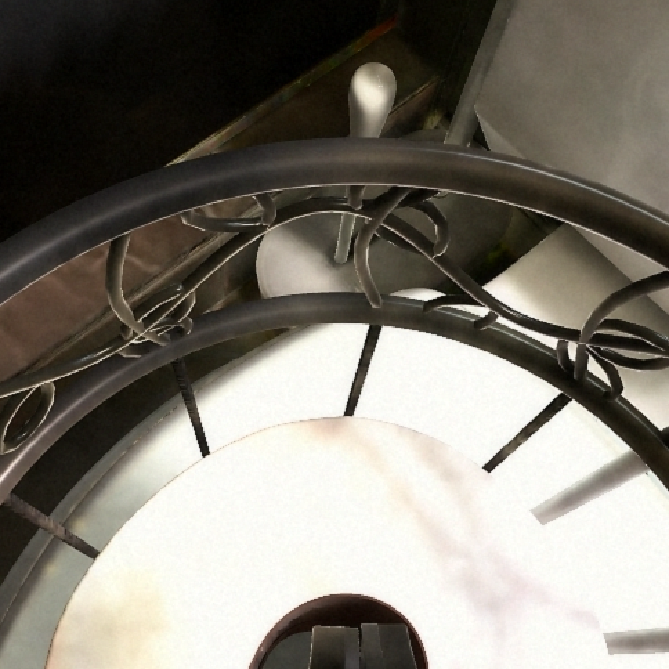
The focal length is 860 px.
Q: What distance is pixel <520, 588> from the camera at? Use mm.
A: ~213 millimetres
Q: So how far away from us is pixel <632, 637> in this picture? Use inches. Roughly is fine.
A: ~8 inches
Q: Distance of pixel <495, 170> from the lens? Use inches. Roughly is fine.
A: ~5 inches
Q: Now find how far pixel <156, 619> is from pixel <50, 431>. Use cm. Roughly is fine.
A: ~7 centimetres
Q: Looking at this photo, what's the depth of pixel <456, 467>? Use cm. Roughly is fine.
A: ~22 centimetres
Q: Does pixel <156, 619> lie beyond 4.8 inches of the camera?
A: Yes
